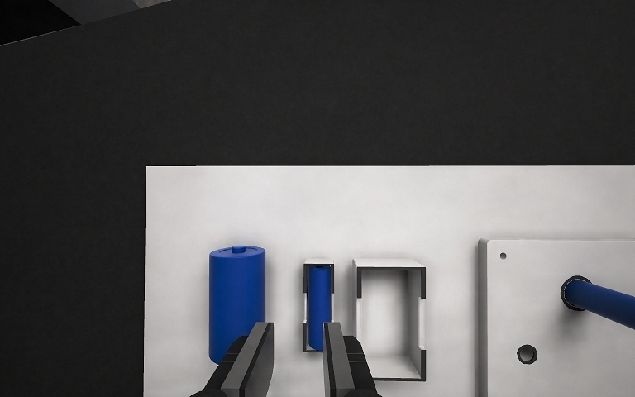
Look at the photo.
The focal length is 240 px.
Operator: Whether point x=249, y=1 is to the gripper's right. (yes/no)
Robot: no
Operator: Which way is point x=348, y=110 from the fingertips, left or right, and how far?
Robot: 30 millimeters to the right
Operator: To point the jaws dead-on at point x=466, y=289, how much should they move horizontally and vertically in the end effector's frame?
Robot: 107 millimeters to the right / 1 millimeter up
Operator: How far away along the pointing direction is point x=249, y=1 from the gripper fingertips?
Robot: 76 millimeters
Operator: fingertips to point x=348, y=110, forward component along the tool axis only?
Robot: 73 millimeters
Operator: Would moving the gripper 160 millimeters in its pointing direction leave it still before point x=466, y=289? (yes/no)
Robot: no
